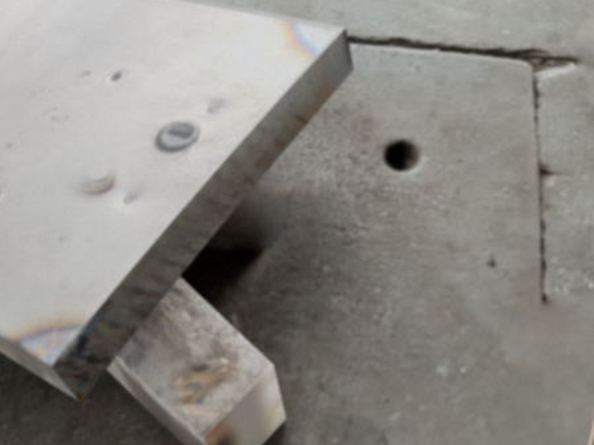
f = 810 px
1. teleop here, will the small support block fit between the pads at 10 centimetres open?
Yes.
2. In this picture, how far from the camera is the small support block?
Around 30.3 centimetres.
